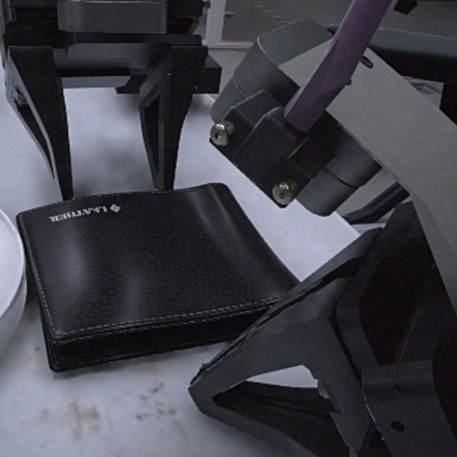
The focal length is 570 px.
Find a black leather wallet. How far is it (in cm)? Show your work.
Pixel: (203, 246)
Endpoints: (34, 291), (270, 248)
Size in the image = √((270 - 34)² + (291 - 248)²) = 240 px
Real size ≈ 10.7 cm
Distance from the camera = focal length · real size / size in the image = 570 · 10.7 / 240 = 25.4 cm
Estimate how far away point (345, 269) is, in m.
0.16
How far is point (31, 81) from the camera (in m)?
0.28
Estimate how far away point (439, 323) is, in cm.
10.9
